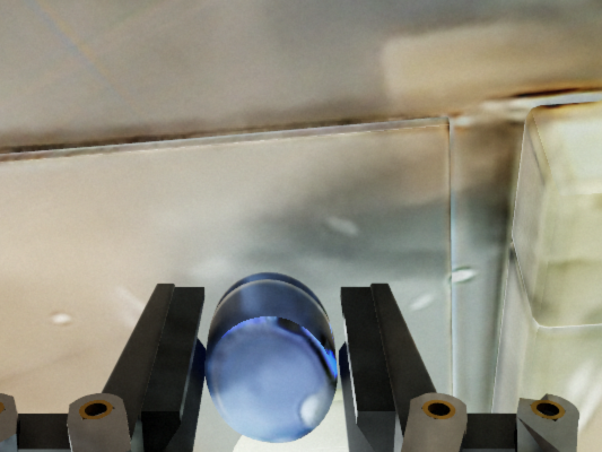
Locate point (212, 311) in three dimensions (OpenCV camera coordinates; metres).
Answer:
(-0.026, 0.025, 0.245)

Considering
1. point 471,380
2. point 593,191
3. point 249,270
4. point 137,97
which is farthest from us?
point 471,380

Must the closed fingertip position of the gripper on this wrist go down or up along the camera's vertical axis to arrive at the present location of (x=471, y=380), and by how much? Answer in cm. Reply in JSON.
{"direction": "down", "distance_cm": 2.6}

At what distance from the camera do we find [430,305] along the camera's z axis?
24.4 centimetres

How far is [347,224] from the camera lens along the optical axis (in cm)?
22.0

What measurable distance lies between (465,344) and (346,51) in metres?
0.115

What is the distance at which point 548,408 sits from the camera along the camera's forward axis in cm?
15.5

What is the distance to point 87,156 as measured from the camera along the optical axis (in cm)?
20.3

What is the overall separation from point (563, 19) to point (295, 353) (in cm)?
9.6

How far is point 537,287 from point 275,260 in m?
0.071

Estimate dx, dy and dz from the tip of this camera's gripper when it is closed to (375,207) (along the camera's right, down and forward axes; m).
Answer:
(0.026, -0.030, 0.002)

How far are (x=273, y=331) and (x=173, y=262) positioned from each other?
0.159ft

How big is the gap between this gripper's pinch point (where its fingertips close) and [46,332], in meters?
0.079

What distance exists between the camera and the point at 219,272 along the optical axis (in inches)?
9.18

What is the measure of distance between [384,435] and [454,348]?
4.21 inches

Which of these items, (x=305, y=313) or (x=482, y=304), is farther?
(x=482, y=304)

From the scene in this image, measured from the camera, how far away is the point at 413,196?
21.3 centimetres

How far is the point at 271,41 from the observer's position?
18.7cm

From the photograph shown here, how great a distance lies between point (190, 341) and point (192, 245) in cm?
4.6

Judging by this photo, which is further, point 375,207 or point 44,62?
point 375,207

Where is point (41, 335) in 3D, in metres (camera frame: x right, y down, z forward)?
(-0.079, 0.033, 0.252)

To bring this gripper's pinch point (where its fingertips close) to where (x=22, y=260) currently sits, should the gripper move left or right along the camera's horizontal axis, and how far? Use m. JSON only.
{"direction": "left", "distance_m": 0.070}

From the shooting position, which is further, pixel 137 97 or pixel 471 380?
pixel 471 380

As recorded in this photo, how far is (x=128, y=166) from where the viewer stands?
8.10 inches

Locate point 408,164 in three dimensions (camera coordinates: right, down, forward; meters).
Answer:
(0.026, -0.015, 0.206)

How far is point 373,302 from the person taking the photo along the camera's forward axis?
203 millimetres

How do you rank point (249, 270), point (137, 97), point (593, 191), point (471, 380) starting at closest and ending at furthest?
1. point (593, 191)
2. point (137, 97)
3. point (249, 270)
4. point (471, 380)
